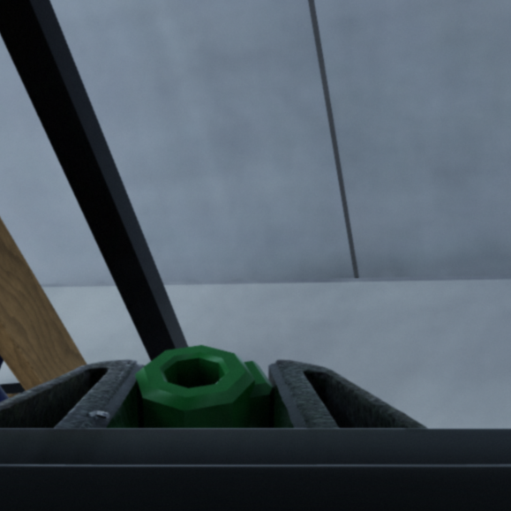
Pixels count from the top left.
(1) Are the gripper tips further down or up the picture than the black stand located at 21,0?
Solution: down
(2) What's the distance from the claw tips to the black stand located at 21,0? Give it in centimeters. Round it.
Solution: 17
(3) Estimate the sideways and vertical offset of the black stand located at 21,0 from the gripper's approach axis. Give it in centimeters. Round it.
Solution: 7 left / 9 up
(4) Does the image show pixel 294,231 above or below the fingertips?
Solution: above
